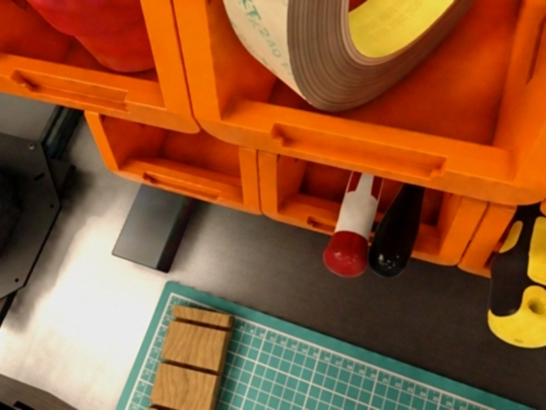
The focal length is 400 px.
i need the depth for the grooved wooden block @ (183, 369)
Approximately 342 millimetres.

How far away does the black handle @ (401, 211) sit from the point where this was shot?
Approximately 191 millimetres.

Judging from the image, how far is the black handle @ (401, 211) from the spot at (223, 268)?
Approximately 229 millimetres.

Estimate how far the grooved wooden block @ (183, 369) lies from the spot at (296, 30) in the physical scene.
Approximately 322 millimetres.

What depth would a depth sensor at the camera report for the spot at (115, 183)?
Approximately 439 millimetres.

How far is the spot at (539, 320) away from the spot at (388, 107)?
Approximately 101 millimetres.

